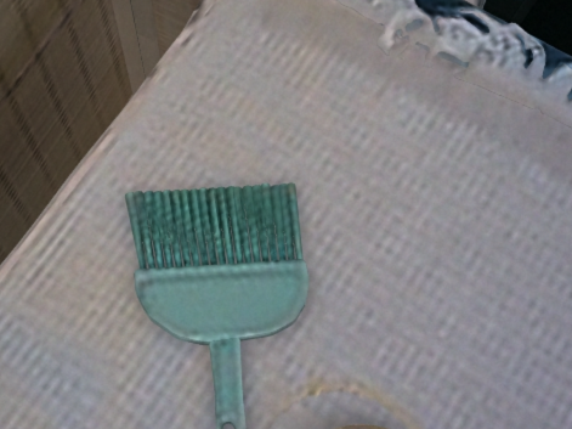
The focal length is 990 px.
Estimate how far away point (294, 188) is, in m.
0.711
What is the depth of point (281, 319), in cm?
67.1
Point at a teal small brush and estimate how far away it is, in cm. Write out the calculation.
Location: (176, 308)
Opposite edges: (158, 326), (302, 311)
Apparent span = √((302 − 158)² + (326 − 311)²) = 145 px
Real span ≈ 9.9 cm
Distance from the camera = focal length × real span ÷ apparent span = 990 × 9.9 ÷ 145 = 67.6 cm
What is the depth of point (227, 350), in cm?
66.6
